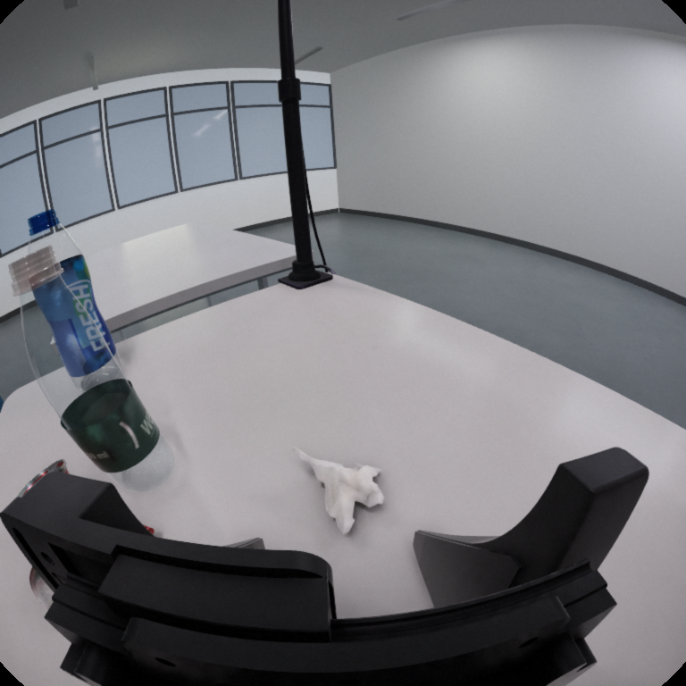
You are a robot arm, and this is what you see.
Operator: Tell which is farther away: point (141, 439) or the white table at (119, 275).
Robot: The white table at (119, 275) is further.
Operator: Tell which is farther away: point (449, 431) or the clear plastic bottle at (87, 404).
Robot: Point (449, 431) is further.
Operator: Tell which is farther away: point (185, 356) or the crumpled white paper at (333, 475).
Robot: Point (185, 356) is further.
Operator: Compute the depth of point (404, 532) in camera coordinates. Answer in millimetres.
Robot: Somewhere near 169 millimetres.
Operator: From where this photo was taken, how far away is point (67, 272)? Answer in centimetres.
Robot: It's roughly 23.7 centimetres from the lens.
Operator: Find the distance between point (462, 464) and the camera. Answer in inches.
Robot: 8.2 inches, roughly.
